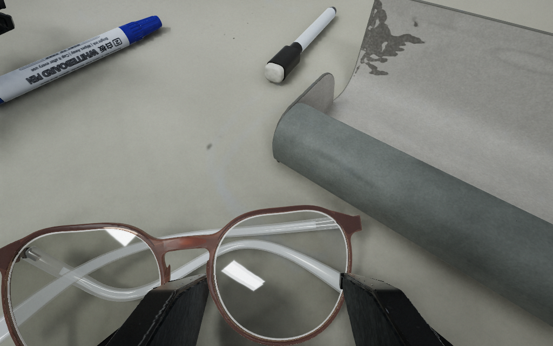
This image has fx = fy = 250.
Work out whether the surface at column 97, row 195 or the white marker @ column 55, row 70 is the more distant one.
I'd go with the white marker @ column 55, row 70.
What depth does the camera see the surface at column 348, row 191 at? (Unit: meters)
Roughly 0.108m from the viewpoint.
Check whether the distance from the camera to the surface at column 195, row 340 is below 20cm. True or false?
true
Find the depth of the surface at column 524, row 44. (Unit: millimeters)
Somewhere near 112mm.
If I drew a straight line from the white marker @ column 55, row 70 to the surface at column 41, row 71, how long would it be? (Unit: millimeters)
Just about 7mm.
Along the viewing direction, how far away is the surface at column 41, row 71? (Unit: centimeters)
16.7cm from the camera.
